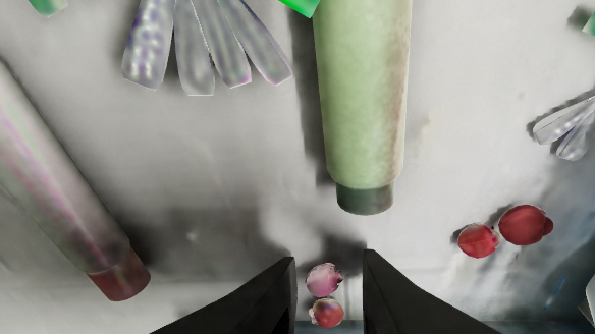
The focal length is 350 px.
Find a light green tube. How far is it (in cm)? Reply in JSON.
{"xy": [369, 81], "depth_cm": 5.8}
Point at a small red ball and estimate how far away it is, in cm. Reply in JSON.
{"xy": [323, 317], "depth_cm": 10.6}
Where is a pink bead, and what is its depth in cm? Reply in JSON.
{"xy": [326, 273], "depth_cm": 9.6}
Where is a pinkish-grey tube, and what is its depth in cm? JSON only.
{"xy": [5, 107], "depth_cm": 6.3}
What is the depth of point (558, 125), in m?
0.073
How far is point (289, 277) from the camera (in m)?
0.088
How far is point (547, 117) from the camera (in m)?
0.074
